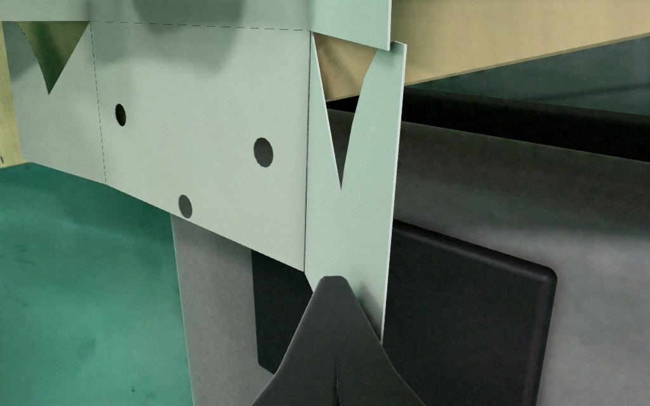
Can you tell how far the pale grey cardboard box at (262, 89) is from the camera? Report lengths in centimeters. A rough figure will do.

15 cm

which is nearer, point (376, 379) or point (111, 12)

point (376, 379)

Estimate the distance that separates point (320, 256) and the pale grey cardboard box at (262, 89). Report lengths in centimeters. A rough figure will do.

5 cm

